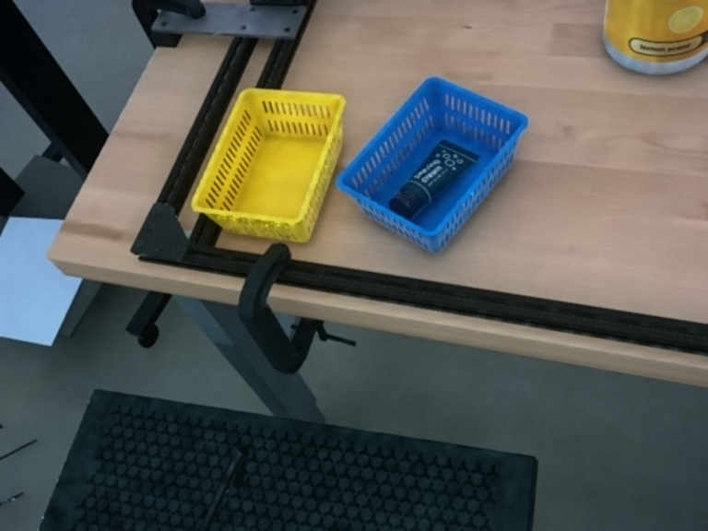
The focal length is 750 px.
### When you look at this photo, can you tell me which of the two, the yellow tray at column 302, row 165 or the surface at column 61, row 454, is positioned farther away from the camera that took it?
the surface at column 61, row 454

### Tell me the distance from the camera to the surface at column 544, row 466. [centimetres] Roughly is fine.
about 139 cm

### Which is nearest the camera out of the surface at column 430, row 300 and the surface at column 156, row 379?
the surface at column 430, row 300

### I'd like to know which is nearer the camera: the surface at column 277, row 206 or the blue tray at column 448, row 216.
the blue tray at column 448, row 216

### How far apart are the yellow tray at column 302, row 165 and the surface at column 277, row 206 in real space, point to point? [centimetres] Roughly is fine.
about 5 cm

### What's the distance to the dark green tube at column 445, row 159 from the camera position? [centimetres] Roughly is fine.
about 73 cm

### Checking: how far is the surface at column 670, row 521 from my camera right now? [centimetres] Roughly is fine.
about 130 cm

